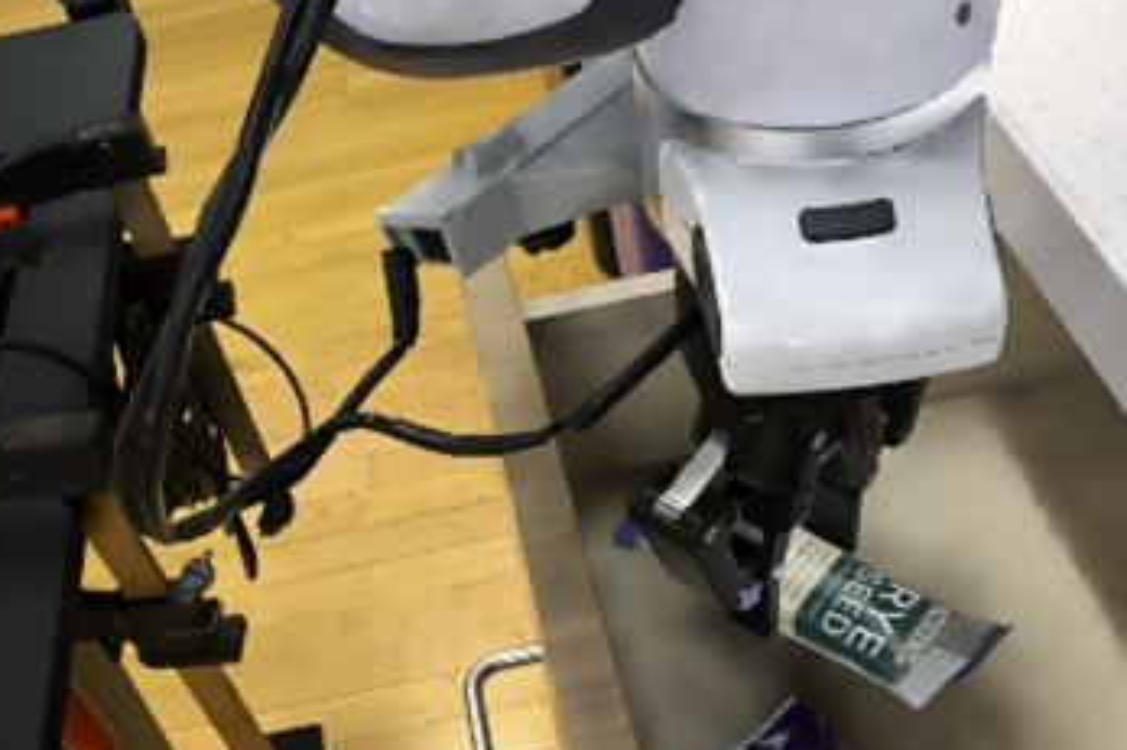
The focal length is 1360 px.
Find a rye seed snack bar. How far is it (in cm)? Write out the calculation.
Position in the image: (940, 644)
Endpoints: (860, 671), (899, 585)
Size in the image = √((899 - 860)² + (671 - 585)²) = 94 px
Physical size ≈ 3.4 cm
Distance from the camera = focal length × physical size / size in the image = 1360 × 3.4 / 94 = 49.2 cm
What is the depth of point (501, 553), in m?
1.504
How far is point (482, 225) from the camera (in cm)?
39.0
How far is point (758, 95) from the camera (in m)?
0.311
